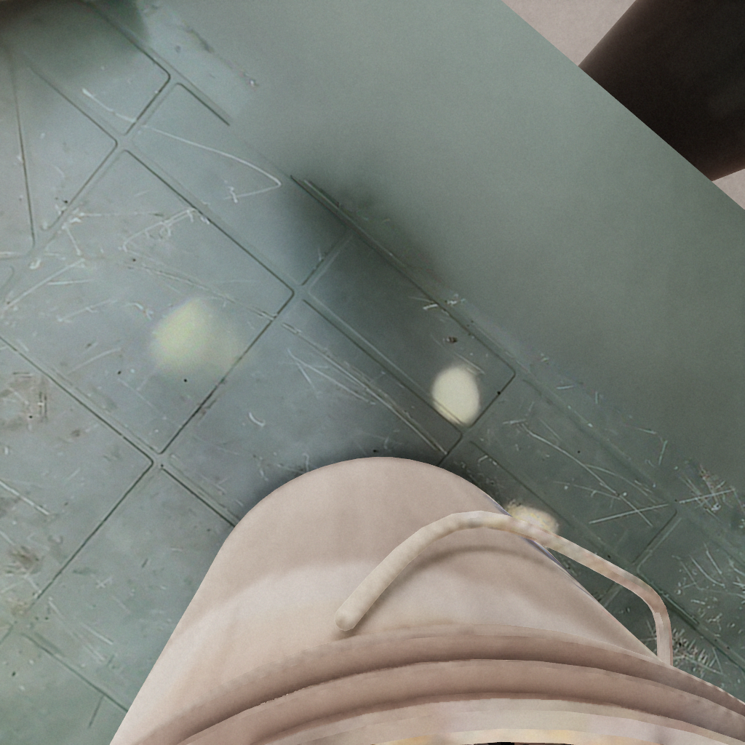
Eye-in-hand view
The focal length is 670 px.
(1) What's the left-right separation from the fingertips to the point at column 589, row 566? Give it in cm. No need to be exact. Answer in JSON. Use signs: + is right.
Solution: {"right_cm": 6}
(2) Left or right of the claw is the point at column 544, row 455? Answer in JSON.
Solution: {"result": "right"}
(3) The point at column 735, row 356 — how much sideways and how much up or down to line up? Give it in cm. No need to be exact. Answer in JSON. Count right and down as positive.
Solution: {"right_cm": 18, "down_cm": -7}
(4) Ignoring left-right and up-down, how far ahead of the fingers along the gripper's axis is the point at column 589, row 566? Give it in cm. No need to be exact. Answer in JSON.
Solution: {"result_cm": 3}
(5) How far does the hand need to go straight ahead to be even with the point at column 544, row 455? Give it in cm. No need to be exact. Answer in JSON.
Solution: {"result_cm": 16}
